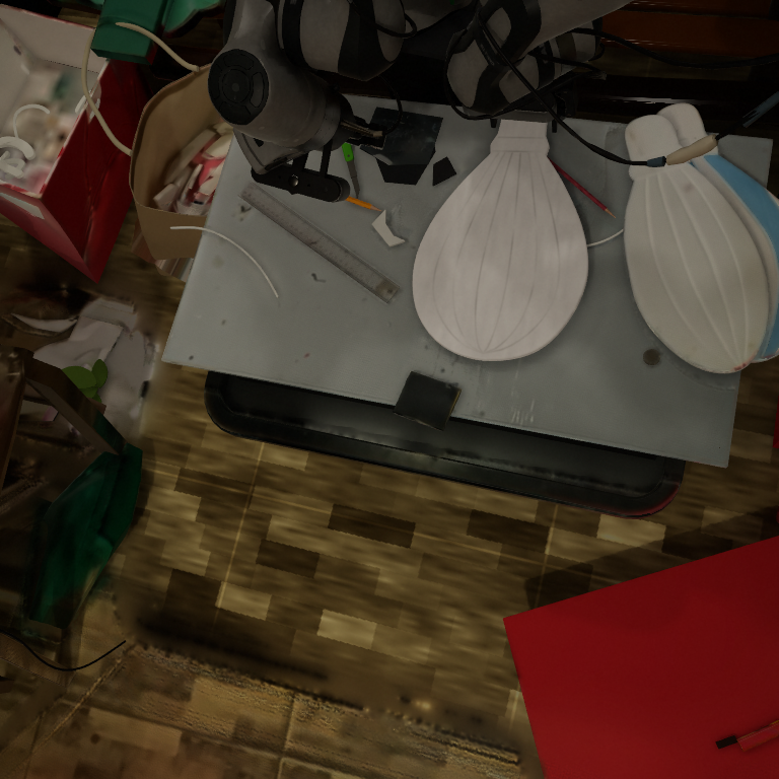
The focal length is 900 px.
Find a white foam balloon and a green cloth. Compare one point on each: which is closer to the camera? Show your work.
White foam balloon: pixel (720, 272), depth: about 119.8 cm
Green cloth: pixel (99, 517), depth: about 172.8 cm
Compare the depths: 119.8 < 172.8
Closer to the camera: white foam balloon
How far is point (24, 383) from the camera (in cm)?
142.8
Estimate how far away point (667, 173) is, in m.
1.248
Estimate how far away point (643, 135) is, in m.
1.269
